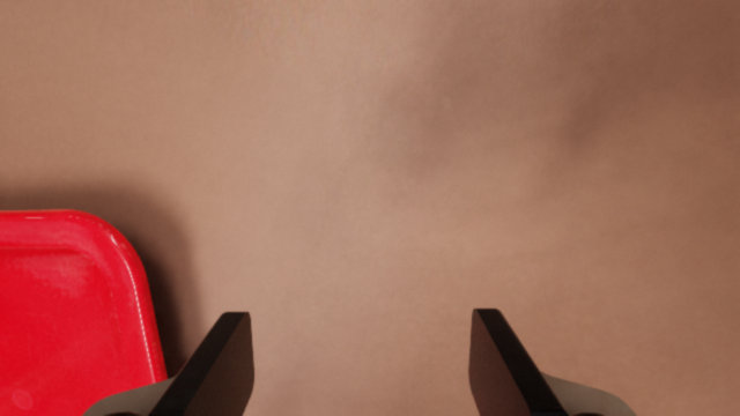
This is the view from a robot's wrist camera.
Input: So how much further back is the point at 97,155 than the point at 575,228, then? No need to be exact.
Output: Looks like 0.03 metres.
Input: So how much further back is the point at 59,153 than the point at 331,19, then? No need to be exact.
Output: Looks like 0.04 metres.
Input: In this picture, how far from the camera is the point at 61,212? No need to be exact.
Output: Roughly 0.19 metres.
